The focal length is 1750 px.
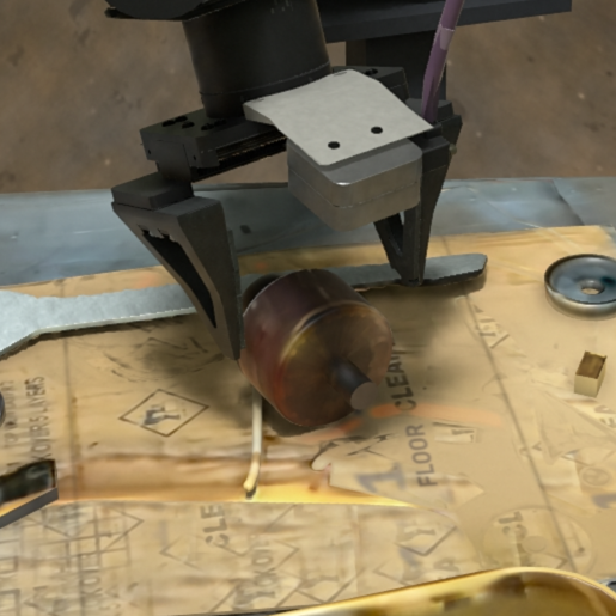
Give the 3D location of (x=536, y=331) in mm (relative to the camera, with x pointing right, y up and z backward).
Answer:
(111, -12, -848)

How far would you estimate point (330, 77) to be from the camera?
0.731 meters

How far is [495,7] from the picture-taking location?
1.132 meters

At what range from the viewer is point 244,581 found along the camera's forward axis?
712 mm

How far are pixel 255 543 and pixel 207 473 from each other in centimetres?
5.1

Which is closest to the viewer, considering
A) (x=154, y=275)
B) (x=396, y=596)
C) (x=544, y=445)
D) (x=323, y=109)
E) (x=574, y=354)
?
(x=396, y=596)

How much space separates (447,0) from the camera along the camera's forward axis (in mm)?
657

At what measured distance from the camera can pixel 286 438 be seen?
30.99 inches

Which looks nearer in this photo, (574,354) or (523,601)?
(523,601)

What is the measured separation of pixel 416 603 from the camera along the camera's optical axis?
2.018 ft

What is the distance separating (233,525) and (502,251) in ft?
0.802

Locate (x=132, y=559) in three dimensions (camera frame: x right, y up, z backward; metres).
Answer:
(-0.073, -0.104, -0.726)

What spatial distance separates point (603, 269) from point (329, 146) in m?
0.251

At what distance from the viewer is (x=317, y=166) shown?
672 millimetres

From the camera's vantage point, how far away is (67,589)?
71.2cm

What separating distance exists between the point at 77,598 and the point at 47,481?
6.8 cm

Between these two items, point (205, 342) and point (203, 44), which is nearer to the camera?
point (203, 44)
